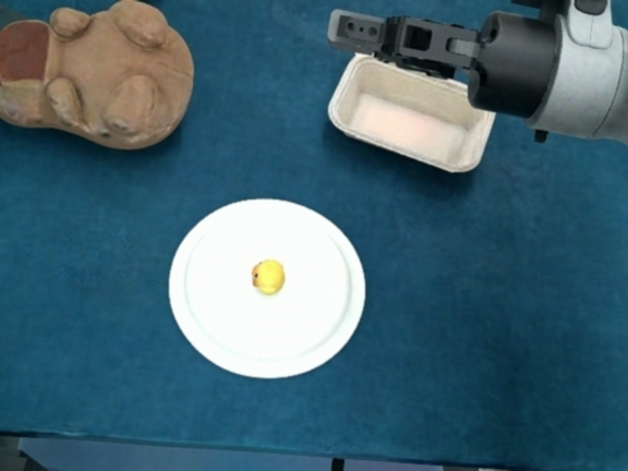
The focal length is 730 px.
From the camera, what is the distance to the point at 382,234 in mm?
809

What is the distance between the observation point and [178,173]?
821 millimetres

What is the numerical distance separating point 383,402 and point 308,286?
140mm

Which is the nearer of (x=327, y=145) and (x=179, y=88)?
(x=179, y=88)

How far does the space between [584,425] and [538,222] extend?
236mm

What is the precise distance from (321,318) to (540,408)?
243 mm

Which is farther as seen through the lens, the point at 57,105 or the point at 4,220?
the point at 4,220

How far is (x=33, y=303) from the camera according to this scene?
29.03 inches

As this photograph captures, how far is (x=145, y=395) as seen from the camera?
2.314 ft

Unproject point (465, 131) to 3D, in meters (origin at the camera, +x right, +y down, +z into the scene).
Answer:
(0.186, -0.128, 0.884)

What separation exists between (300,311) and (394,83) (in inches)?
12.48

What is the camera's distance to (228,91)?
880 mm

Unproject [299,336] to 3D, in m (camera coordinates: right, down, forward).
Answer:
(-0.015, 0.101, 0.726)

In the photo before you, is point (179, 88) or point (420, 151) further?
point (420, 151)

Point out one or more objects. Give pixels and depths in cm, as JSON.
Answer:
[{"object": "brown toy capybara", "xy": [97, 74], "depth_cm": 73.0}, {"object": "white plate", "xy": [274, 323], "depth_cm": 73.0}]

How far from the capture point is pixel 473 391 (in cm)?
73.5

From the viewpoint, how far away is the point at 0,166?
80.5 centimetres

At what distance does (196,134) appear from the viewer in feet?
2.78
